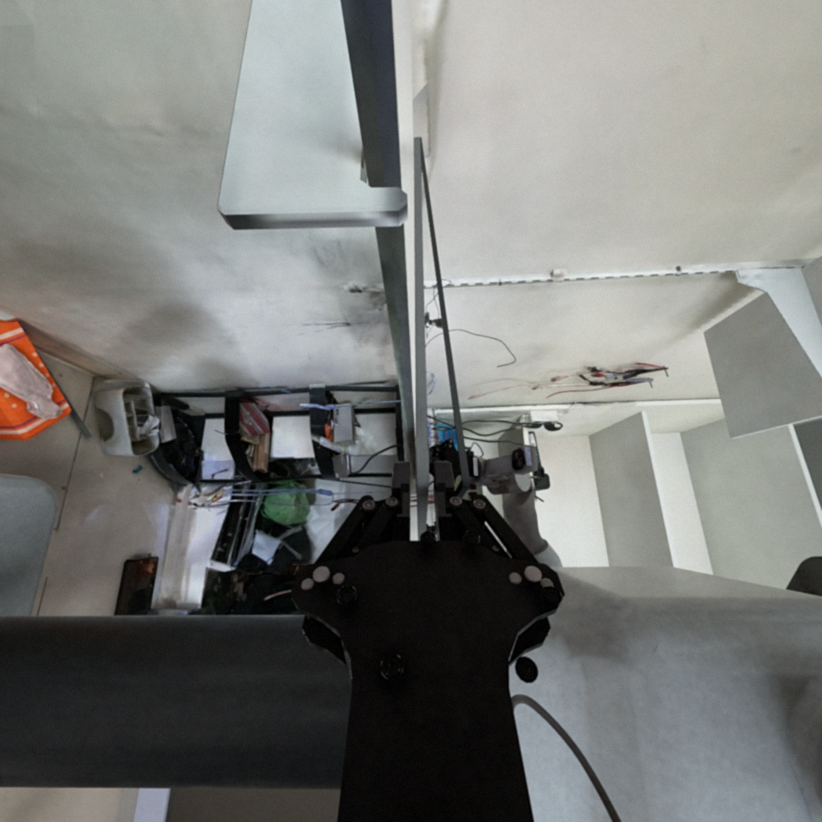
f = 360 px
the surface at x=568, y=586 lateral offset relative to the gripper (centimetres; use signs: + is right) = +15.0
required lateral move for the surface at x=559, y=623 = right
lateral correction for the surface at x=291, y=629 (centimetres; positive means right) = -12.0
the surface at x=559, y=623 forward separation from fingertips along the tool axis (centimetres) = 1.4
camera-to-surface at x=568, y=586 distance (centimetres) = 35.9
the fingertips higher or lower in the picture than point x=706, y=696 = higher
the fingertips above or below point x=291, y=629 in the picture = above
